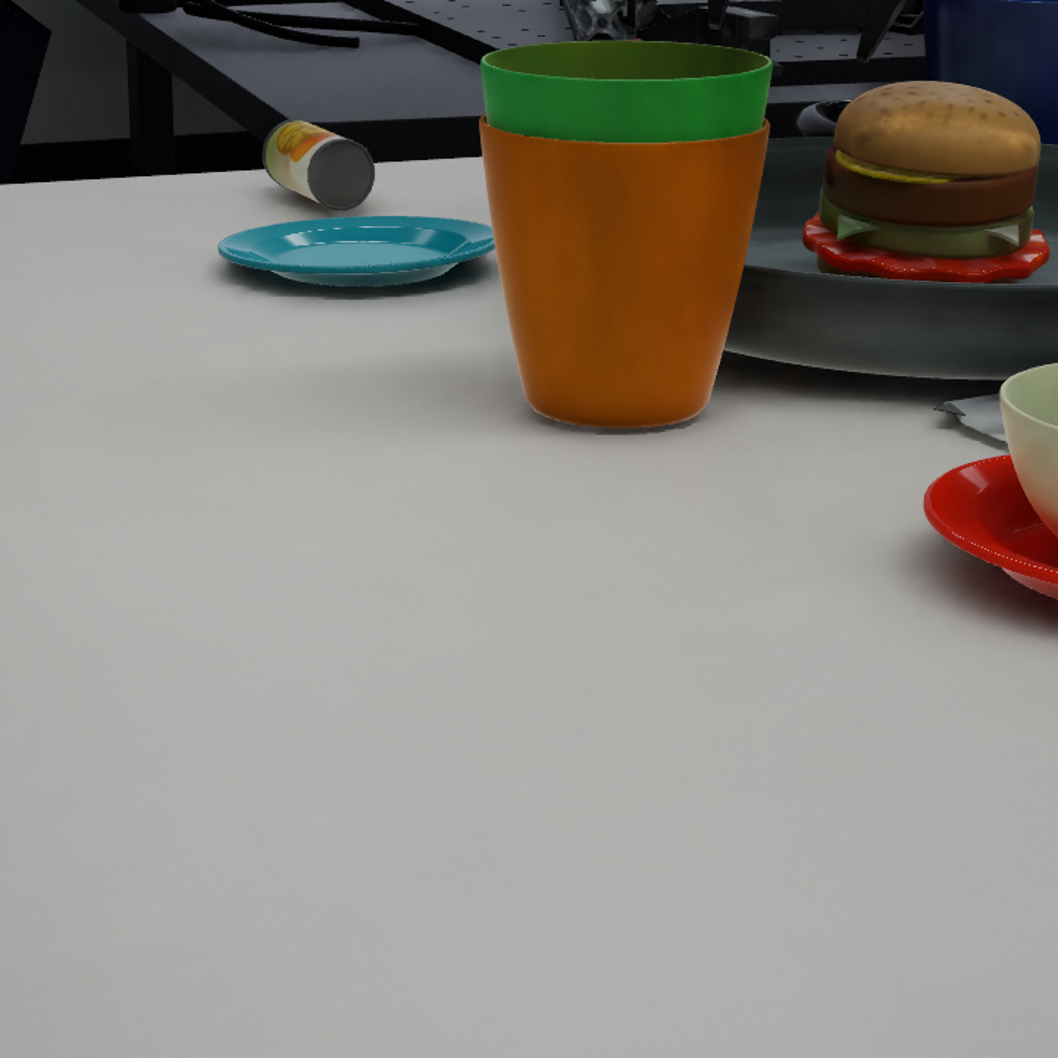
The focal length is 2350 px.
closer one (the small blue plate located at (348, 260), the orange cup located at (589, 306)): The orange cup
the orange cup located at (589, 306) grasp width: 6.6 centimetres
farther from lens, the small toy can located at (303, 156) or the green cup located at (545, 78): The small toy can
